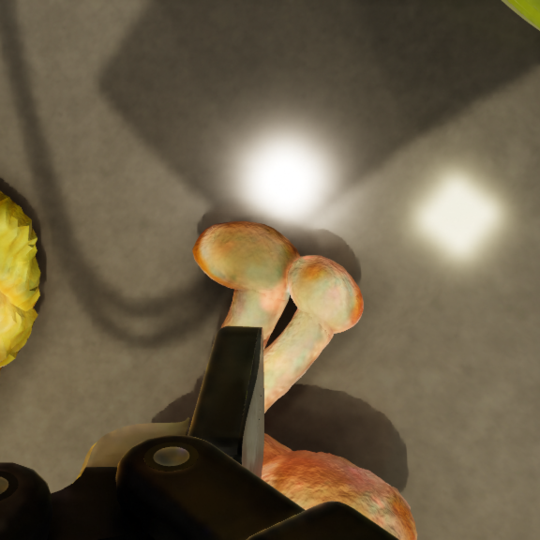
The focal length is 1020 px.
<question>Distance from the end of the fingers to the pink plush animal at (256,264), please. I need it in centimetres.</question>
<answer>Straight-line range from the fingertips to the pink plush animal at (256,264): 16.9 cm.</answer>
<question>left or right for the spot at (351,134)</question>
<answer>With the gripper as reference, the spot at (351,134) sits to the left.</answer>
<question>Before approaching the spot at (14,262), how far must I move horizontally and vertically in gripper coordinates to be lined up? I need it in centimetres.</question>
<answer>In the tool frame, pointing the fingers straight at the spot at (14,262) calls for a shift of 13.7 cm left and 4.3 cm down.</answer>
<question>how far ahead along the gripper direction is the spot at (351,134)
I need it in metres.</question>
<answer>Moving straight along its axis, the tool tip reaches the level of the spot at (351,134) after 0.187 m.</answer>
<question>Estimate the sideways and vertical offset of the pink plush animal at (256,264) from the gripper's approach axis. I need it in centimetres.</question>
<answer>Aligning the claw with the pink plush animal at (256,264) in gripper coordinates takes 5.7 cm left and 4.1 cm down.</answer>
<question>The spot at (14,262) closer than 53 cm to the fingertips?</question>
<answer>Yes.</answer>
